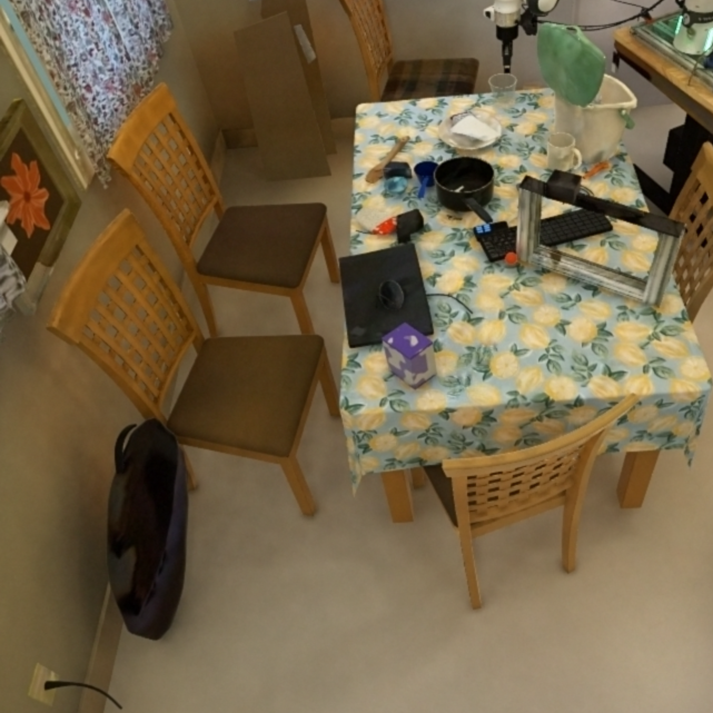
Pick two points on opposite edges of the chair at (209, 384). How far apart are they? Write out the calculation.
Actual size ≈ 75.5 cm
Endpoints: (63, 287), (299, 443)
Size in pixels = √((299 - 63)² + (443 - 287)²) = 283 px
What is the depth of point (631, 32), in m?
2.644
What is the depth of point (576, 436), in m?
1.398
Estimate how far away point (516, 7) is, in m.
2.264
